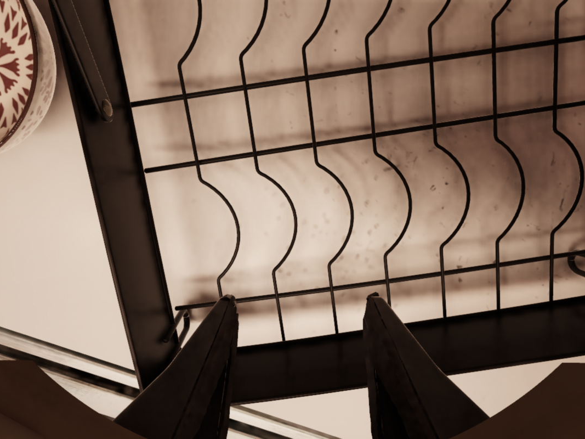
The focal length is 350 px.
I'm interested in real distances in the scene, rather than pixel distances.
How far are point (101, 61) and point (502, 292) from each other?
28.8cm

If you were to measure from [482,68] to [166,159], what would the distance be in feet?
0.691

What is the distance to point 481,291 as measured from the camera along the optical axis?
9.73 inches

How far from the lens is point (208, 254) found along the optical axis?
0.241 meters

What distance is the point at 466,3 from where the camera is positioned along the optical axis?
0.210 metres

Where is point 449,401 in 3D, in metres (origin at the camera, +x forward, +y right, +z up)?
(0.064, 0.029, -0.034)

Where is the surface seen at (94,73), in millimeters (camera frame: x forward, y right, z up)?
(155, -88, 65)

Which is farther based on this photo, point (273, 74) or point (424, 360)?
point (273, 74)

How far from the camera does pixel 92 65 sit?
155mm

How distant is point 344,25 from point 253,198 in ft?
0.399

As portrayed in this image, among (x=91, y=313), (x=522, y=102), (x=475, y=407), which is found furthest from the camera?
(x=91, y=313)

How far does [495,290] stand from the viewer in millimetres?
247

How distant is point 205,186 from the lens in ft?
0.759

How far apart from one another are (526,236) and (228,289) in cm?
21.2

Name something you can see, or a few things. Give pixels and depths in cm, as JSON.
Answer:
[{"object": "black dish rack", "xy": [522, 336], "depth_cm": 19.8}]

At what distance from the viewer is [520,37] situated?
8.44 inches

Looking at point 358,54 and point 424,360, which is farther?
point 358,54

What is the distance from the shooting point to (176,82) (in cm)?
21.9
